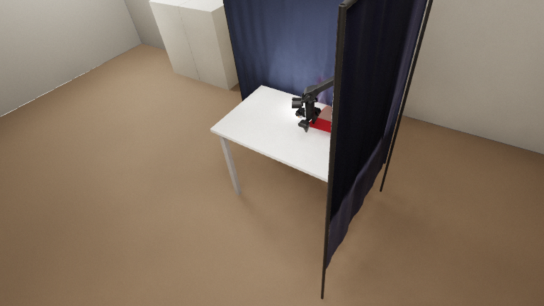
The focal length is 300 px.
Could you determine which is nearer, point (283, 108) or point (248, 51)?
point (283, 108)

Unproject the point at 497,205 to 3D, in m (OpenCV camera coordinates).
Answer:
(1.689, 0.390, 2.229)

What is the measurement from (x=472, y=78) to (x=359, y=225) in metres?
1.563

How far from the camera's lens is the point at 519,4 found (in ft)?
6.630

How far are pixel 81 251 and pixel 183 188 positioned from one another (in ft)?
2.911

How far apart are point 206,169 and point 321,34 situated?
158.3 centimetres

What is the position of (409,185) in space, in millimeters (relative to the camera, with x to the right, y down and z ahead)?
(1117, 269, 2427)

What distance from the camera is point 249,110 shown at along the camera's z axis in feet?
6.927

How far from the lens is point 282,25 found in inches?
75.88

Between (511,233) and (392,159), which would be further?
(392,159)

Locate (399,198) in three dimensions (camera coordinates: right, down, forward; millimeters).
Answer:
(1009, 360, 2348)

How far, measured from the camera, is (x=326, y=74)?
196.0 centimetres

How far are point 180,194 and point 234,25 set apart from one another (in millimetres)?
1450

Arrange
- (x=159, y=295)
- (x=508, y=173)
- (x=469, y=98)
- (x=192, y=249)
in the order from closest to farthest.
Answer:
(x=159, y=295), (x=192, y=249), (x=508, y=173), (x=469, y=98)

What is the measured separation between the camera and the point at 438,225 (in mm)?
2155

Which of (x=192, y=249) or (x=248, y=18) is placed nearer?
(x=248, y=18)

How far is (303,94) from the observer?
171.8 centimetres

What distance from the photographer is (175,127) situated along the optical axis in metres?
3.272

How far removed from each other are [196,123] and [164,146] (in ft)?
1.423

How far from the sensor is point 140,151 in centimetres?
303.2

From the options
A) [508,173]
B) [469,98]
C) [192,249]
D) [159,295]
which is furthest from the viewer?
[469,98]

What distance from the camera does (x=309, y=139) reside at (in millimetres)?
1839

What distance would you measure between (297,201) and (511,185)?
5.541ft
